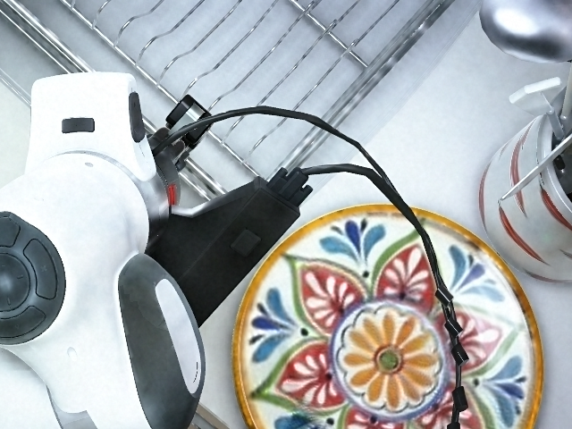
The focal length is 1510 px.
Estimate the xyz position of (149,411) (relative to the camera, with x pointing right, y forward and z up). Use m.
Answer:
(-0.077, 0.849, -0.111)

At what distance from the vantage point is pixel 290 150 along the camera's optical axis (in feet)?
4.20

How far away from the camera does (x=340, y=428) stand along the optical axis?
1.23 meters

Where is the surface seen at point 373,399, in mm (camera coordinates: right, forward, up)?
(72, 1244, -152)

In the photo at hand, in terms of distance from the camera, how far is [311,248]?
125.0 cm

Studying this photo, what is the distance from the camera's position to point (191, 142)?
104.4cm

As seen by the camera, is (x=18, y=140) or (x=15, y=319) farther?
(x=18, y=140)

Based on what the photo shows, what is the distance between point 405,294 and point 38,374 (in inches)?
19.42

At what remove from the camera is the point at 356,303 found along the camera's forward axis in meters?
1.26

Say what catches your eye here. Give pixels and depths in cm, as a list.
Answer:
- silver wire dish rack [336, 118]: 116.1 cm
- white scraper [536, 105]: 106.4 cm

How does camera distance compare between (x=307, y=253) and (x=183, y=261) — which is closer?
(x=183, y=261)

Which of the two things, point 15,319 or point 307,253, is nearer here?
point 15,319

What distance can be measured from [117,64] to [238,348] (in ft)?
0.85

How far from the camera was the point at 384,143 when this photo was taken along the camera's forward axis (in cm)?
130.0

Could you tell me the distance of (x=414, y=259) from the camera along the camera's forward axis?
1273mm

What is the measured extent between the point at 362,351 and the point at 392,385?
0.04 m

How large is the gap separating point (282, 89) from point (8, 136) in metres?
0.23

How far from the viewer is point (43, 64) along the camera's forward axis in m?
1.26
